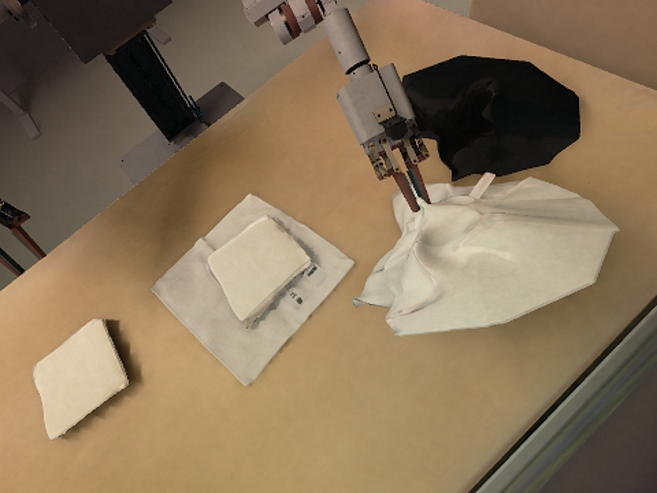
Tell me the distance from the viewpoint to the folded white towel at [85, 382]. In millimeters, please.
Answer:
674
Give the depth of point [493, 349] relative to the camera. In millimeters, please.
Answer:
626
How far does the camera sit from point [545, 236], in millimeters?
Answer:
450
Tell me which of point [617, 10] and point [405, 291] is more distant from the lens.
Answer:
point [617, 10]
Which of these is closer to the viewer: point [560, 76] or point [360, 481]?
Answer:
point [360, 481]
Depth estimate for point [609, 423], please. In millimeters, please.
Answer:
461
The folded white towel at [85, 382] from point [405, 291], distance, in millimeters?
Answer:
598
